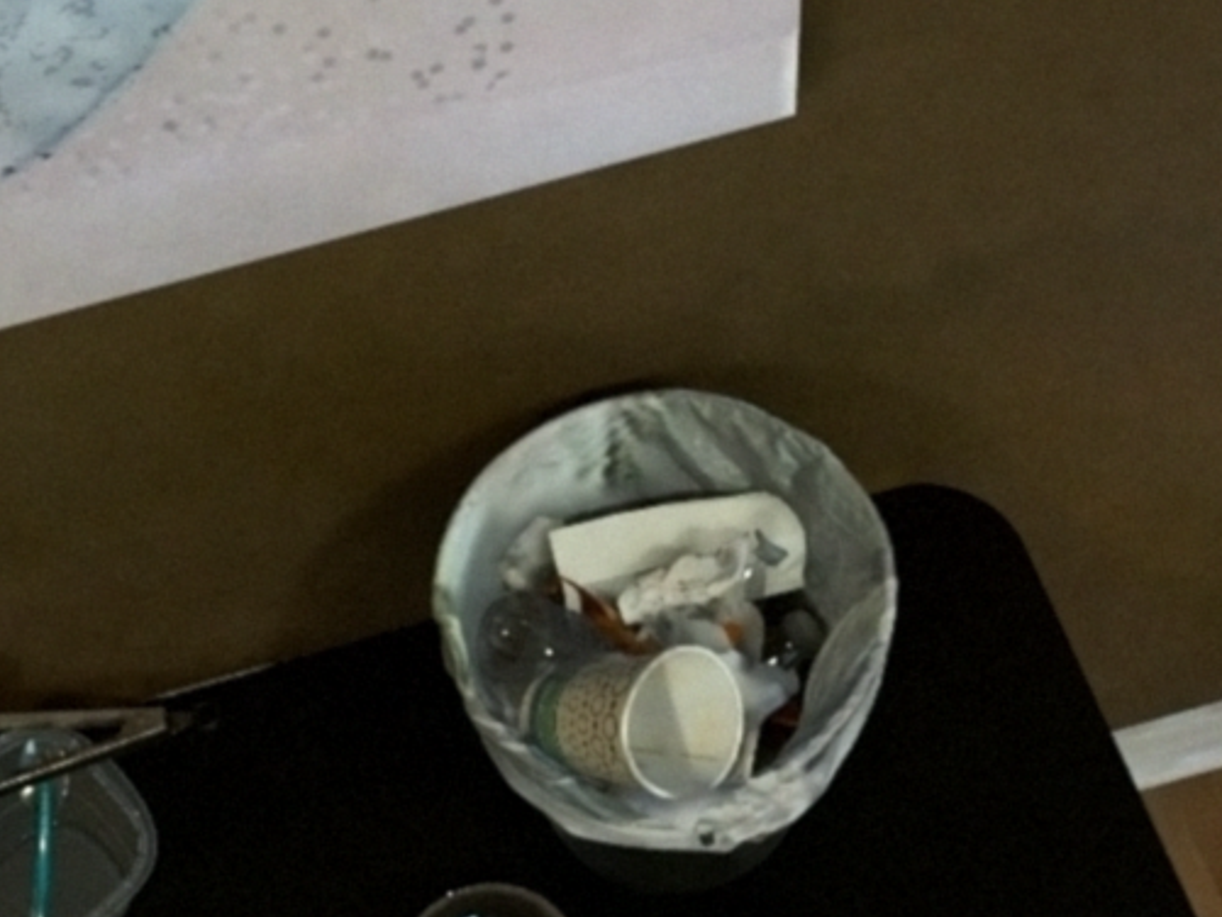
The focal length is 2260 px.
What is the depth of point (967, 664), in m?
1.615
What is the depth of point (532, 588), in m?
1.453
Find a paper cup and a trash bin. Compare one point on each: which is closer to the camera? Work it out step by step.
Paper cup: at (574, 732), depth ≈ 128.7 cm
Trash bin: at (630, 432), depth ≈ 143.3 cm
Comparison: 128.7 < 143.3
Closer: paper cup
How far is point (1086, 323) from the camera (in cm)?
155.7
